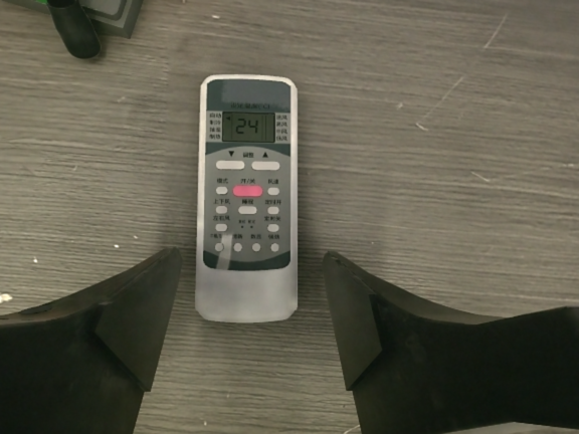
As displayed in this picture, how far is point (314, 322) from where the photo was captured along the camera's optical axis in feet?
0.538

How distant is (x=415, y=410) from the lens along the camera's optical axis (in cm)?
7.1

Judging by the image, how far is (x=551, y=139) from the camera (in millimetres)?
191

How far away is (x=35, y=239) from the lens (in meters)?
0.146

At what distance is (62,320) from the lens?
5.9 cm

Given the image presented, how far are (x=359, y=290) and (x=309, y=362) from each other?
0.285 ft

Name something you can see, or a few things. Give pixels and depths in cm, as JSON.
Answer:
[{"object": "white remote control", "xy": [258, 221], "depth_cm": 14.7}, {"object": "black stand", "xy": [74, 22], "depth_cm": 13.4}]

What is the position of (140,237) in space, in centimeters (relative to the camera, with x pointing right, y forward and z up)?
(-8.6, 15.4, -1.2)

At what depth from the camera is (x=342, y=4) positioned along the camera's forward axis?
179 millimetres

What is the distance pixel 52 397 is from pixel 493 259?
0.703 ft

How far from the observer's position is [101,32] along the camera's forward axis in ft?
0.518

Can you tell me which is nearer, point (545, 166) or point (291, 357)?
point (291, 357)

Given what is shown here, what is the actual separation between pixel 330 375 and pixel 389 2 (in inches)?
9.10

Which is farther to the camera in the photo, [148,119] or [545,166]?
[545,166]

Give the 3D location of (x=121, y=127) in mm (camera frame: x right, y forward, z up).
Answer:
(-99, 156, 53)

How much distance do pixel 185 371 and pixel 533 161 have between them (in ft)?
0.806

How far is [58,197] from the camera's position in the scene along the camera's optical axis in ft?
0.489

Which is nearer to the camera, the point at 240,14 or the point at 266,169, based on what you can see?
the point at 266,169
